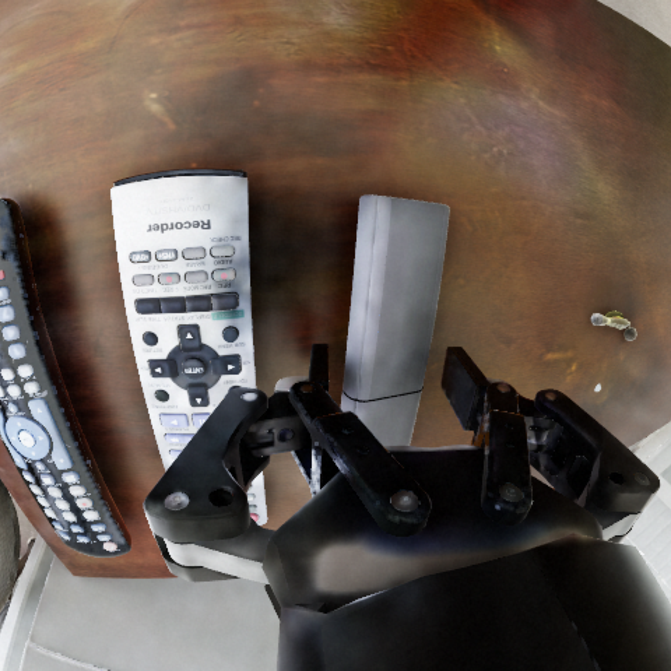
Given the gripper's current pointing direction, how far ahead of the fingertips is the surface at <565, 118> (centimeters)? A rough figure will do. 4 centimeters
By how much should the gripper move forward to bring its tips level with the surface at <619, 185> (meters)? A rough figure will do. 0.05 meters
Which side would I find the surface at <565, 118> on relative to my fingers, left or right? Right
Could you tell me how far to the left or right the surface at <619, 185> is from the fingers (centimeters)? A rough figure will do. 17 centimeters to the right
